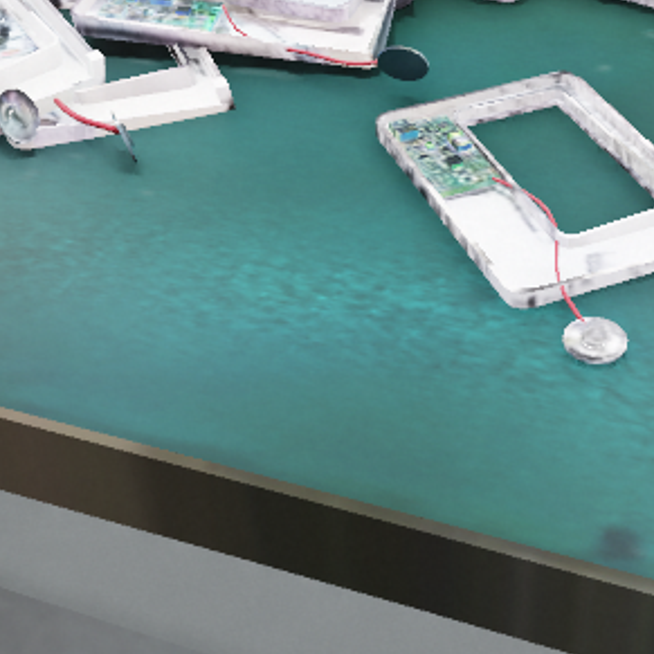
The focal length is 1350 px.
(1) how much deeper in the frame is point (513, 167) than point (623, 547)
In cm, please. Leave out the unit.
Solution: 11.2
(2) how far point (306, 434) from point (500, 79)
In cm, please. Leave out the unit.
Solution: 16.4
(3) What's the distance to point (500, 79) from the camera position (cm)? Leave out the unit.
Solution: 41.7
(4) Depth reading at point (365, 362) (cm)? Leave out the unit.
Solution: 31.8
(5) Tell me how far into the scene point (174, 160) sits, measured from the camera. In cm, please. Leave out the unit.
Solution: 39.1
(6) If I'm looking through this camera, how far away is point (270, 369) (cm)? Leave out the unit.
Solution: 31.8
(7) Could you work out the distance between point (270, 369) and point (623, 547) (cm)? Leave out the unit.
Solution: 9.5
